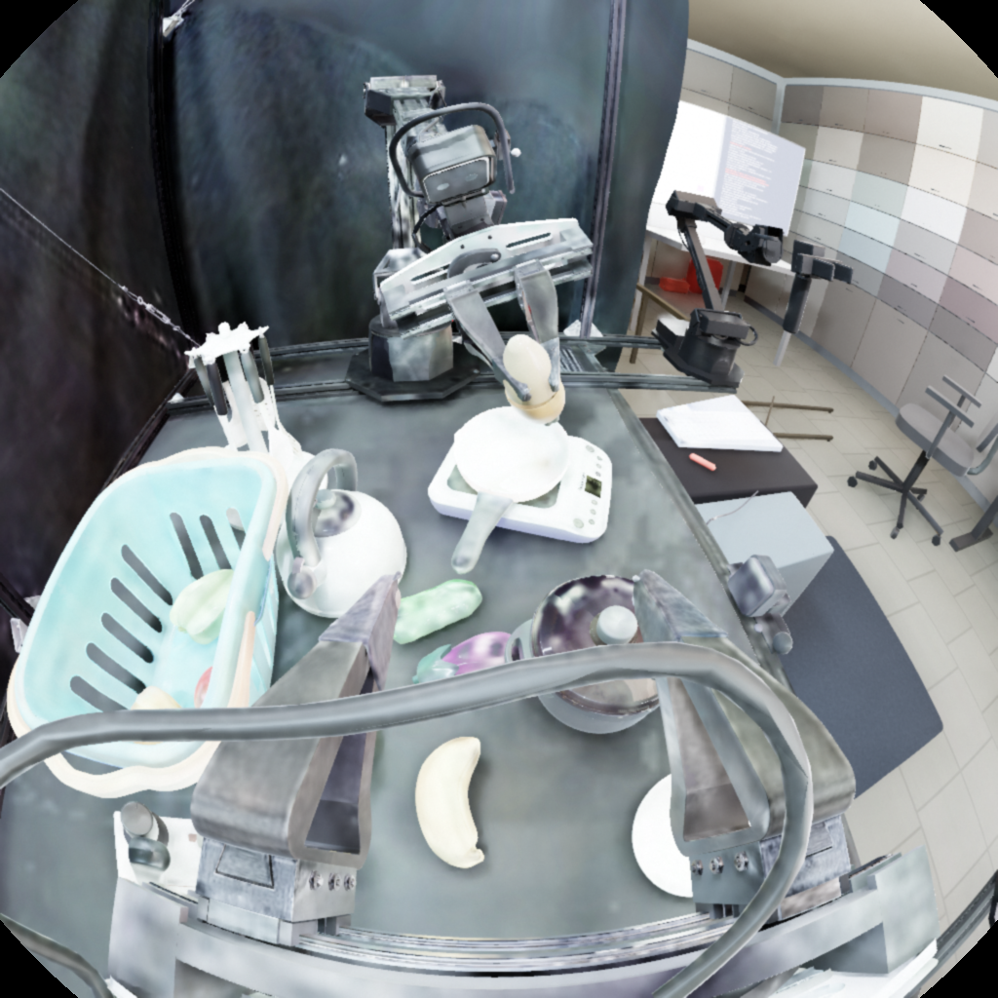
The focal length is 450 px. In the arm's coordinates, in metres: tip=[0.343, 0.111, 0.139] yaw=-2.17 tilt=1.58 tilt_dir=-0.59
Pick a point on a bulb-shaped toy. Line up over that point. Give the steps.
Bulb-shaped toy: pixel (523, 364)
Going straight down, the gripper lands at: (490, 769)
Offset right in the image ≈ 0.009 m
Offset up in the image ≈ 0.164 m
Image right, in the arm's axes = (cos(yaw), sin(yaw)) = (cos(-2.17), sin(-2.17)) = (-0.564, -0.826)
Image up, in the arm's axes = (-sin(yaw), cos(yaw)) = (0.826, -0.564)
Move = offset right × image right + offset up × image up = 0.009 × (-0.564, -0.826) + 0.164 × (0.826, -0.564) = (0.130, -0.100) m
Target = tip + move = (0.343, 0.111) + (0.130, -0.100) = (0.473, 0.011) m
Distance to move = √(0.130² + (-0.100)²) = 0.164 m
Lined up already (within 0.02 m)? 0.164 ≥ 0.02, so no
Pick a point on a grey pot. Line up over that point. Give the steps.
Grey pot: pixel (572, 720)
Going straight down, the gripper lands at: (490, 769)
Offset right in the image ≈ 0.055 m
Offset up in the image ≈ 0.029 m
Image right, in the arm's axes = (cos(yaw), sin(yaw)) = (cos(-2.17), sin(-2.17)) = (-0.564, -0.826)
Image up, in the arm's axes = (-sin(yaw), cos(yaw)) = (0.826, -0.564)
Move = offset right × image right + offset up × image up = 0.055 × (-0.564, -0.826) + 0.029 × (0.826, -0.564) = (-0.007, -0.062) m
Target = tip + move = (0.343, 0.111) + (-0.007, -0.062) = (0.336, 0.049) m
Distance to move = √((-0.007)² + (-0.062)²) = 0.062 m
Lined up already (within 0.02 m)? 0.062 ≥ 0.02, so no
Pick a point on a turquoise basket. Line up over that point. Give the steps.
Turquoise basket: pixel (265, 497)
Going straight down, the gripper lands at: (490, 769)
Offset right in the image ≈ -0.162 m
Offset up in the image ≈ 0.130 m
Image right, in the arm's axes = (cos(yaw), sin(yaw)) = (cos(-2.17), sin(-2.17)) = (-0.564, -0.826)
Image up, in the arm's axes = (-sin(yaw), cos(yaw)) = (0.826, -0.564)
Move = offset right × image right + offset up × image up = -0.162 × (-0.564, -0.826) + 0.130 × (0.826, -0.564) = (0.199, 0.060) m
Target = tip + move = (0.343, 0.111) + (0.199, 0.060) = (0.542, 0.171) m
Distance to move = √(0.199² + 0.060²) = 0.208 m
Lined up already (within 0.02 m)? 0.208 ≥ 0.02, so no
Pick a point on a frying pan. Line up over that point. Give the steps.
Frying pan: pixel (535, 452)
Going straight down, the gripper lands at: (490, 769)
Offset right in the image ≈ 0.040 m
Offset up in the image ≈ 0.305 m
Image right, in the arm's axes = (cos(yaw), sin(yaw)) = (cos(-2.17), sin(-2.17)) = (-0.564, -0.826)
Image up, in the arm's axes = (-sin(yaw), cos(yaw)) = (0.826, -0.564)
Move = offset right × image right + offset up × image up = 0.040 × (-0.564, -0.826) + 0.305 × (0.826, -0.564) = (0.229, -0.205) m
Target = tip + move = (0.343, 0.111) + (0.229, -0.205) = (0.572, -0.094) m
Distance to move = √(0.229² + (-0.205)²) = 0.307 m
Lined up already (within 0.02 m)? 0.307 ≥ 0.02, so no
